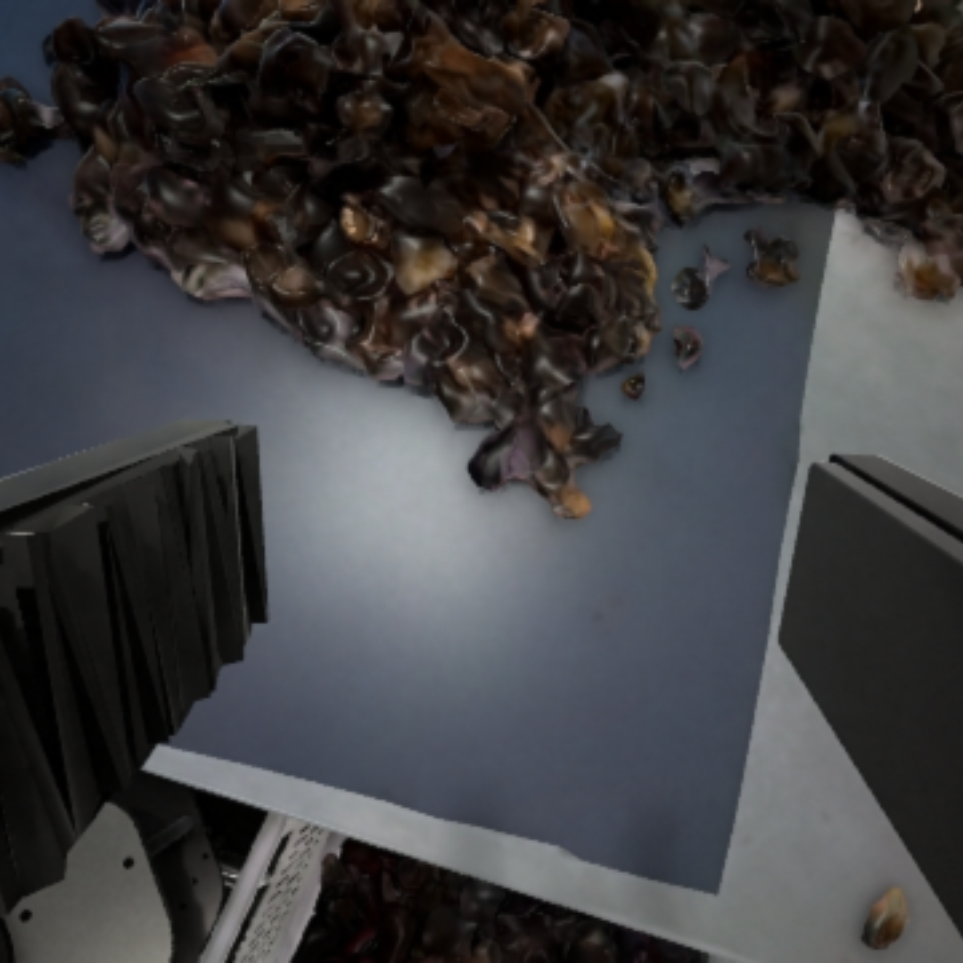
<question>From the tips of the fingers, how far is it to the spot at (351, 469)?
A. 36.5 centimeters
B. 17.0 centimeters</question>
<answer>A. 36.5 centimeters</answer>
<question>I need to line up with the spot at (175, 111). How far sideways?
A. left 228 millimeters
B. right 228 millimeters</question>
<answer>A. left 228 millimeters</answer>
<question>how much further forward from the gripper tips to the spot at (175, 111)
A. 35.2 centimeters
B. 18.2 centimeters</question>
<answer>A. 35.2 centimeters</answer>
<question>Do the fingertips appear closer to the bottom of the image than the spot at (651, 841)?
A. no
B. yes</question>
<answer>A. no</answer>
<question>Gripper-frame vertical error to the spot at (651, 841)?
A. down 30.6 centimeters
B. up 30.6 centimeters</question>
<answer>A. down 30.6 centimeters</answer>
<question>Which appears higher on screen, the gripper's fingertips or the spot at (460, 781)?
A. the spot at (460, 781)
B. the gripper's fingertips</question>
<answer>B. the gripper's fingertips</answer>
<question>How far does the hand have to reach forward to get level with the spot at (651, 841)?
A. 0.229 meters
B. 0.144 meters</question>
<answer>A. 0.229 meters</answer>
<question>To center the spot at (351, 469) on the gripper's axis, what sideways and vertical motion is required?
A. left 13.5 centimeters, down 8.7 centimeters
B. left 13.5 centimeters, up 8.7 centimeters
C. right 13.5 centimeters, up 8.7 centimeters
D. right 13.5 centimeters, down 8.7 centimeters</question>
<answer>A. left 13.5 centimeters, down 8.7 centimeters</answer>
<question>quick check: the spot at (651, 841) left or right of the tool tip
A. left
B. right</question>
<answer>B. right</answer>
